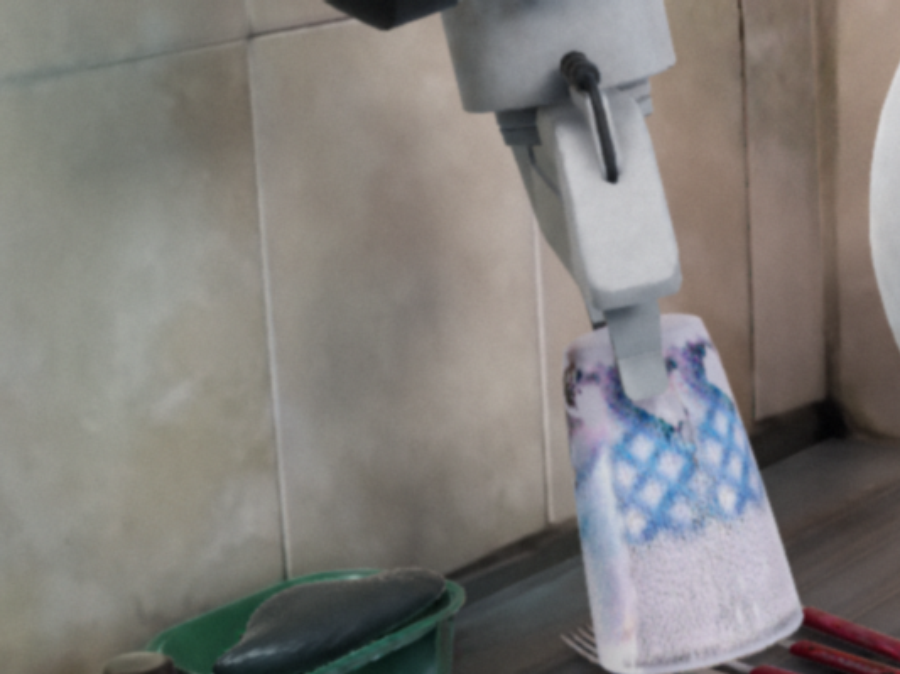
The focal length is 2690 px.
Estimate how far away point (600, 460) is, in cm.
108.2
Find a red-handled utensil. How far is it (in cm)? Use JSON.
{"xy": [824, 652], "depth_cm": 126.2}
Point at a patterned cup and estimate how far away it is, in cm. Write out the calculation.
Pixel: (693, 522)
Endpoints: (577, 514), (759, 475)
Apparent size = √((759 - 577)² + (514 - 475)²) = 186 px
Real size ≈ 7.6 cm
Distance from the camera = focal length · real size / apparent size = 2690 · 7.6 / 186 = 109.9 cm
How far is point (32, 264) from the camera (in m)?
1.090
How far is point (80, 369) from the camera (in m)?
1.118
